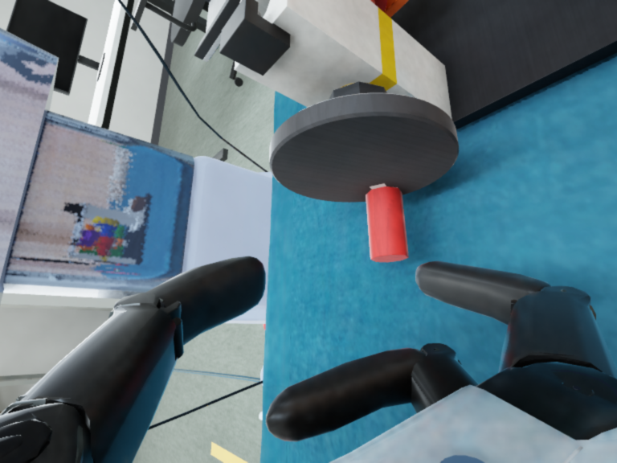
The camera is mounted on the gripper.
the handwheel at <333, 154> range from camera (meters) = 0.146
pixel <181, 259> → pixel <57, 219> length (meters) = 0.130
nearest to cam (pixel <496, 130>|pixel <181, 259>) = pixel <496, 130>
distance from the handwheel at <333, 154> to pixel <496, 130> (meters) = 0.093
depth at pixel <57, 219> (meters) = 0.387
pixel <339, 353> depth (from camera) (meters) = 0.236
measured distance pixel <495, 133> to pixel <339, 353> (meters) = 0.165
